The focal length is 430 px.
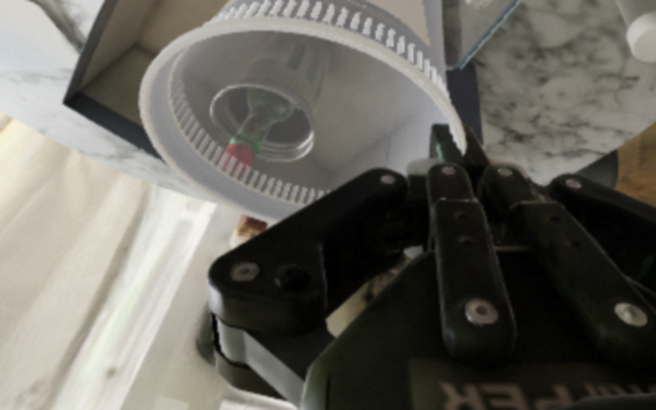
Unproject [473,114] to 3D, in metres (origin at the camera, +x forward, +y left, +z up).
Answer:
(0.374, -0.141, 0.087)

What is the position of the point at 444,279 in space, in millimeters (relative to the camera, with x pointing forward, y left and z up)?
(81, -23, -13)

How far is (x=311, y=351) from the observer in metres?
0.085

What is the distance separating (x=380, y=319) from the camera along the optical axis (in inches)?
3.21

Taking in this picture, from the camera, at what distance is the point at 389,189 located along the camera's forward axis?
0.114 m

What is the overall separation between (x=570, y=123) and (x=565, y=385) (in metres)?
0.490

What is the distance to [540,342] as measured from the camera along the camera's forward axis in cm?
7.5

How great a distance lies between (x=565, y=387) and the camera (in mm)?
68

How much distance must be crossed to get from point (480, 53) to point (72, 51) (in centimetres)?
49.2

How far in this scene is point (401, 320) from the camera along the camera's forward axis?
0.265ft

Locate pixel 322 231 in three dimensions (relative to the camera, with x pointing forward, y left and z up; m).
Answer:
(0.100, -0.001, -0.004)

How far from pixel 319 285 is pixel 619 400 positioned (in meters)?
0.054

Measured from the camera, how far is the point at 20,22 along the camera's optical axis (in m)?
0.532

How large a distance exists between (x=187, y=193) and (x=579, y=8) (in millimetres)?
698

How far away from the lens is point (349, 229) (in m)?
0.106

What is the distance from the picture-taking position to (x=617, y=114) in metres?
0.435
